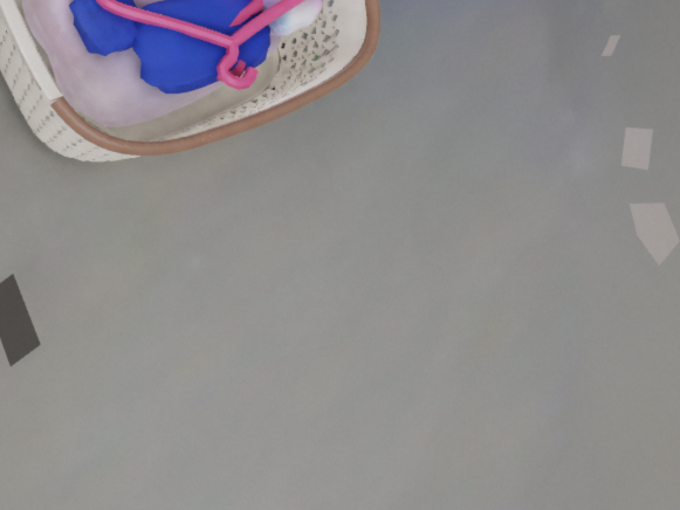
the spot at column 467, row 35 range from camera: 104 centimetres
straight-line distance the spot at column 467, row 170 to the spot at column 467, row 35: 15 centimetres
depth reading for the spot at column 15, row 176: 79 centimetres
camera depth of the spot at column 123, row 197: 83 centimetres
